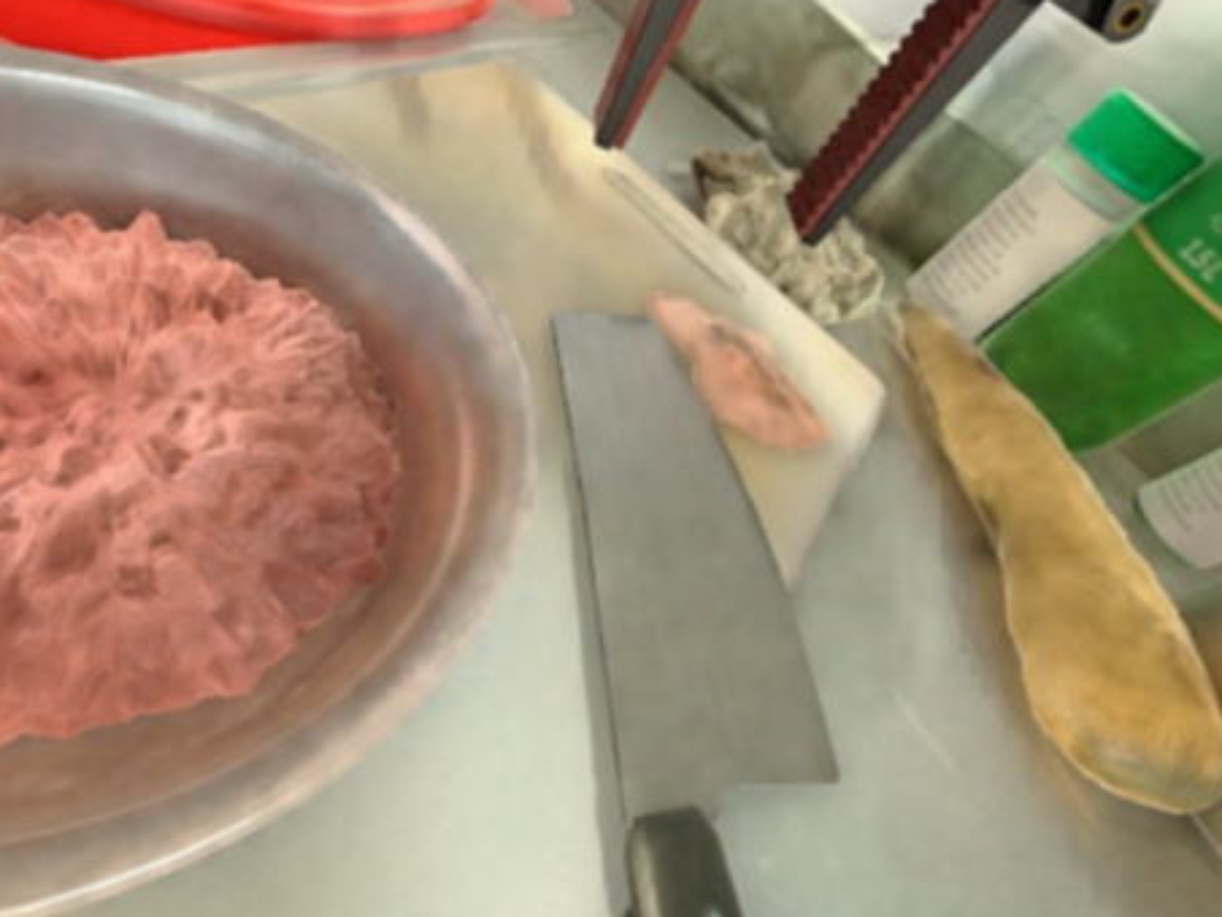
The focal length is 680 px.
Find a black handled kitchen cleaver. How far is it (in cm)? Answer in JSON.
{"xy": [682, 664], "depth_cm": 20.5}
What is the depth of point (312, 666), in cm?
15.0
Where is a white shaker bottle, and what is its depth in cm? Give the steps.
Position in the image: (1074, 201)
Edges: (986, 208), (1048, 281)
Span in pixels = sqrt((1048 - 986)**2 + (281 - 208)**2) = 96 px
Real span ~ 5.9 cm
Depth = focal length * real span / span in pixels = 680 * 5.9 / 96 = 41.8 cm
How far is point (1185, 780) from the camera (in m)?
0.260
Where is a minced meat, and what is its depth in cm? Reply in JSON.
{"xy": [220, 461], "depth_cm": 14.3}
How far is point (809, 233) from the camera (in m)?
0.200
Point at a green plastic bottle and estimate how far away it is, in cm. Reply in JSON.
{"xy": [1109, 339], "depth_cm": 38.6}
